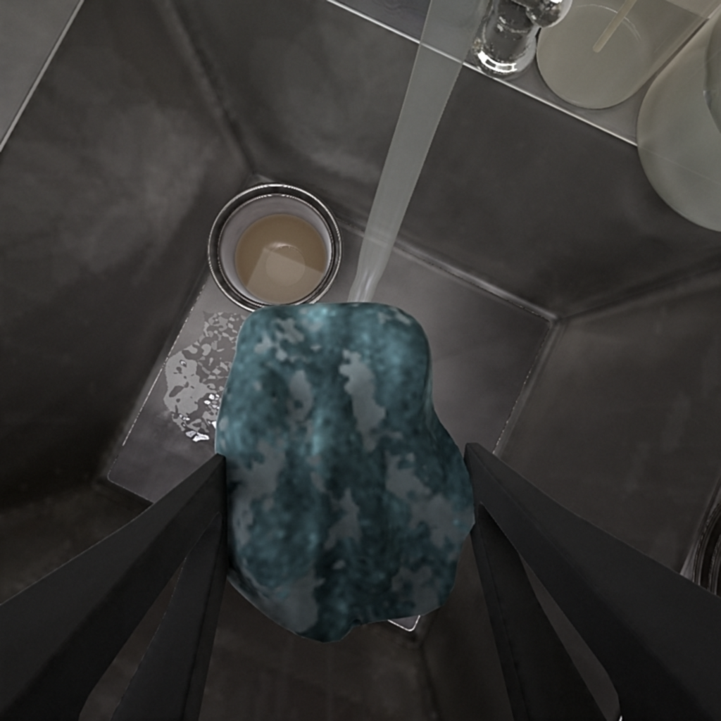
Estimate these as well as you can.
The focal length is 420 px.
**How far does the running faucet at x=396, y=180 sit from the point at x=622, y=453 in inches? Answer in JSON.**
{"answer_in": 13.4}

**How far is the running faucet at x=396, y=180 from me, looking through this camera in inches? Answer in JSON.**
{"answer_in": 5.5}

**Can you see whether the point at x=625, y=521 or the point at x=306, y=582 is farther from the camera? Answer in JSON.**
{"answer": "point at x=625, y=521"}

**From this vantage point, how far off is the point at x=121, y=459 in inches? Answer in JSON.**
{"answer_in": 23.0}

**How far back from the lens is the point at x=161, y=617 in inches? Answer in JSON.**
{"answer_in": 16.0}

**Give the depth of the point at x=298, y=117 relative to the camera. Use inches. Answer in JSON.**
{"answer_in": 17.0}

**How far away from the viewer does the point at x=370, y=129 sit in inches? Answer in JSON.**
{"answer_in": 15.6}

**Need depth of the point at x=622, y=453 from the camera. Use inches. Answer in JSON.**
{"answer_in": 14.3}

